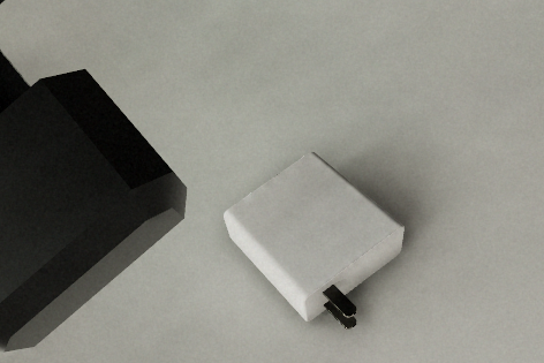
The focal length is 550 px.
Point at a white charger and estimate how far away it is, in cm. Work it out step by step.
Position in the image: (316, 210)
Edge pixels: (269, 179), (361, 281)
Size in pixels = √((361 - 269)² + (281 - 179)²) = 137 px
Real size ≈ 6.6 cm
Distance = focal length · real size / size in pixels = 550 · 6.6 / 137 = 26.5 cm
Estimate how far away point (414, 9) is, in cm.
35.9
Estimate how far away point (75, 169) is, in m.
0.117
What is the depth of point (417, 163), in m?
0.293
